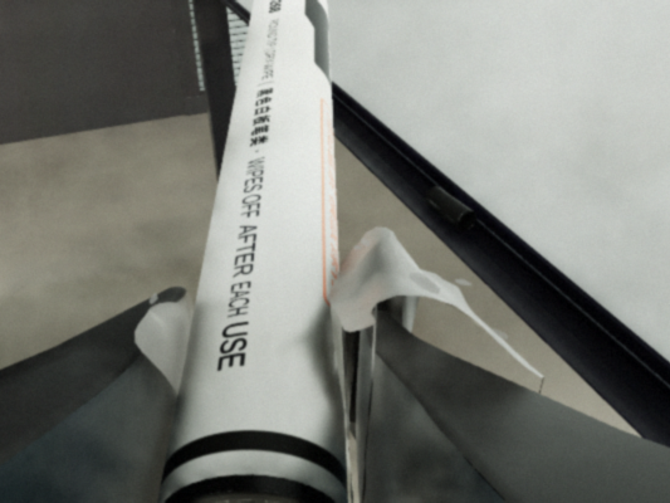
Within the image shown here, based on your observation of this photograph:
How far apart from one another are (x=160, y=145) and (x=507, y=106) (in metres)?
1.748

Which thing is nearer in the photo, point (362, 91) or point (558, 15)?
point (558, 15)

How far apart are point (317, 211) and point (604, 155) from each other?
0.261 m

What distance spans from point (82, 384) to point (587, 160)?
302 millimetres

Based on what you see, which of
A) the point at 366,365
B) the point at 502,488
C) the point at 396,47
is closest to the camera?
the point at 502,488

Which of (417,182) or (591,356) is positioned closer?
(591,356)

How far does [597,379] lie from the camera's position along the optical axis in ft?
0.995

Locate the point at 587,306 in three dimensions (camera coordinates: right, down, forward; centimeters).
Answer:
(12.4, 2.7, 33.6)

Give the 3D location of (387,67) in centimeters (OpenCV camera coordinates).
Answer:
(3.7, -12.8, 47.0)

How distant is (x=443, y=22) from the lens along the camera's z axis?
0.392 meters

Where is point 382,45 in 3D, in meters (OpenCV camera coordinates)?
(0.033, -0.142, 0.468)

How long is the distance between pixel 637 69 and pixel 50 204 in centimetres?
166.5

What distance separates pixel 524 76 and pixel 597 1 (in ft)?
0.195

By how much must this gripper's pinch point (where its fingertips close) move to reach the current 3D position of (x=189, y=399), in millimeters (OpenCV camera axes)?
(-5, 1, -24)

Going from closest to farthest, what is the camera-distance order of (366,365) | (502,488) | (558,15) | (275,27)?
1. (502,488)
2. (366,365)
3. (275,27)
4. (558,15)

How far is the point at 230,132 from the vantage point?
0.295 ft

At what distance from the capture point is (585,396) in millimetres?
1172

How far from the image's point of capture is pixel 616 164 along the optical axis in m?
0.297

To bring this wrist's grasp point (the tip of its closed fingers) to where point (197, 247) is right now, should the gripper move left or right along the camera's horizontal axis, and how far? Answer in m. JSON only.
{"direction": "left", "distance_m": 0.308}

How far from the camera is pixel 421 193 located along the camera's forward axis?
0.446 m

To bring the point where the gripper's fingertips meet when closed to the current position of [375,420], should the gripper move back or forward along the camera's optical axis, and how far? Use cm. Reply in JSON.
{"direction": "back", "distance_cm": 2.2}

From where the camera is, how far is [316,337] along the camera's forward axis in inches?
2.40

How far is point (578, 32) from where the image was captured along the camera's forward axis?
0.975ft

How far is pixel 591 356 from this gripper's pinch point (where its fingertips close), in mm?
275

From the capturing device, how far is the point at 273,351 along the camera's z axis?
0.057 m

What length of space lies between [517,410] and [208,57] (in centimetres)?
93.5

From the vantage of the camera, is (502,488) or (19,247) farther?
(19,247)
